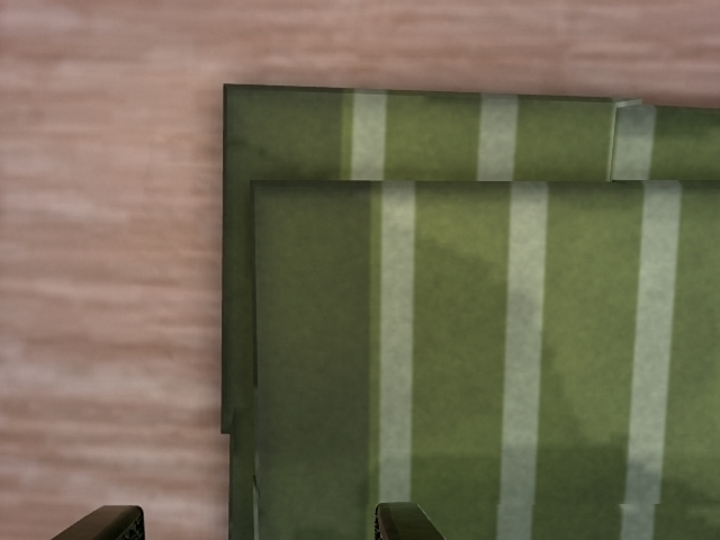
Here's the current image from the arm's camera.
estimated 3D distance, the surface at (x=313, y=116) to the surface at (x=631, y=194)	6.5 cm
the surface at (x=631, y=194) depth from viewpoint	15.5 cm
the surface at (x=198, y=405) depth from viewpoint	17.3 cm
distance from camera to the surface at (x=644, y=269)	15.7 cm
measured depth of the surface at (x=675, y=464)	16.4 cm
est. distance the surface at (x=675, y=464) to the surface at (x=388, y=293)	7.0 cm
